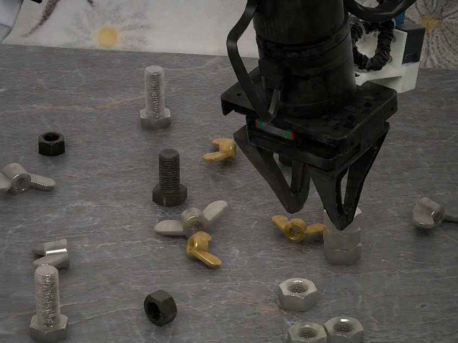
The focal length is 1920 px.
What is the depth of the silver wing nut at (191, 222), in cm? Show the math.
Actual size ≈ 5.1 cm
Endpoints: (155, 232), (222, 214)
Size in pixels = √((222 − 155)² + (232 − 214)²) = 69 px
Distance = focal length × actual size ÷ size in pixels = 1920 × 5.1 ÷ 69 = 141.9 cm
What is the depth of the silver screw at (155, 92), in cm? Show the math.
Actual size ≈ 5.2 cm
Endpoints: (155, 65), (155, 129)
Size in pixels = 129 − 65 = 64 px
Distance = focal length × actual size ÷ size in pixels = 1920 × 5.2 ÷ 64 = 156.0 cm
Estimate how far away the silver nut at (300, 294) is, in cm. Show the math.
Actual size ≈ 2.6 cm
Endpoints: (278, 294), (316, 294)
Size in pixels = 316 − 278 = 38 px
Distance = focal length × actual size ÷ size in pixels = 1920 × 2.6 ÷ 38 = 131.4 cm
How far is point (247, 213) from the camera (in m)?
1.434
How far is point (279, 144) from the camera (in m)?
1.253
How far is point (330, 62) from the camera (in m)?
1.218
